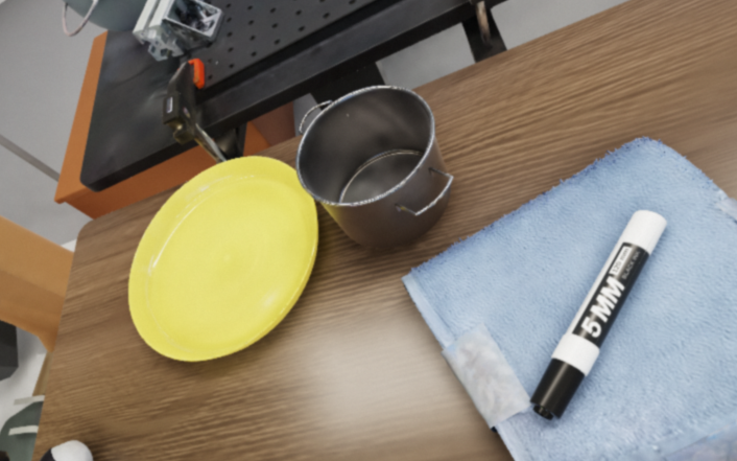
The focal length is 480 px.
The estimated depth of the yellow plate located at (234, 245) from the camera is 16 inches.
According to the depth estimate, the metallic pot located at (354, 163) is 15 inches from the camera.
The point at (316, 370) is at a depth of 13 inches.
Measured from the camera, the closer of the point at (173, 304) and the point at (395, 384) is the point at (395, 384).
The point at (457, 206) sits 14 inches from the camera.
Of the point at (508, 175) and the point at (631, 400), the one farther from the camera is the point at (508, 175).
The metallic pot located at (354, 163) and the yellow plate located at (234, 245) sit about 5 inches from each other.
